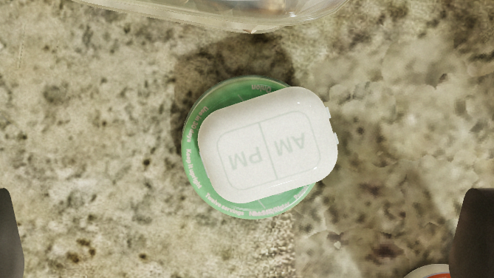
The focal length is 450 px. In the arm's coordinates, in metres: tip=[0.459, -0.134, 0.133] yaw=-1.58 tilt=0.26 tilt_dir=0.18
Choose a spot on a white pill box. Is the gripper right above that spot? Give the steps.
White pill box: at (261, 157)
Where the gripper would land: (232, 117)
Offset right in the image ~ 0.012 m
Offset up in the image ~ -0.017 m
Image right, in the arm's axes = (cos(yaw), sin(yaw)) = (cos(-1.58), sin(-1.58)) = (-0.009, -1.000)
Image up, in the arm's axes = (-sin(yaw), cos(yaw)) = (1.000, -0.009)
Move = offset right * image right + offset up * image up = 0.012 * (-0.009, -1.000) + (-0.017) * (1.000, -0.009) = (-0.017, -0.012) m
Goal = tip + move = (0.459, -0.134) + (-0.017, -0.012) = (0.442, -0.146) m
Distance to move = sqrt((-0.017)**2 + (-0.012)**2) = 0.021 m
Lined up (within 0.02 m)? 0.021 >= 0.02, so no
